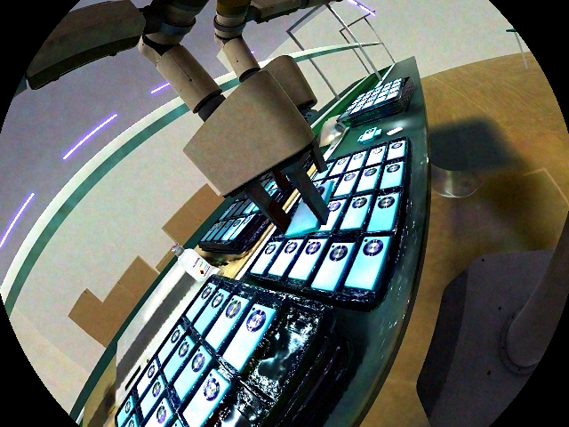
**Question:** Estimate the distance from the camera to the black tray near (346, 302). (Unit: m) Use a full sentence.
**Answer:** The camera sees the black tray near (346, 302) at a depth of 0.280 meters.

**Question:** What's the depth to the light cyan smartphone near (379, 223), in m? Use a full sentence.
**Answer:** Along the camera's viewing axis, the light cyan smartphone near (379, 223) is 0.359 meters out.

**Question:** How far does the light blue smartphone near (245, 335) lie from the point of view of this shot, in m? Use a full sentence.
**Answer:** The camera sees the light blue smartphone near (245, 335) at a depth of 0.254 meters.

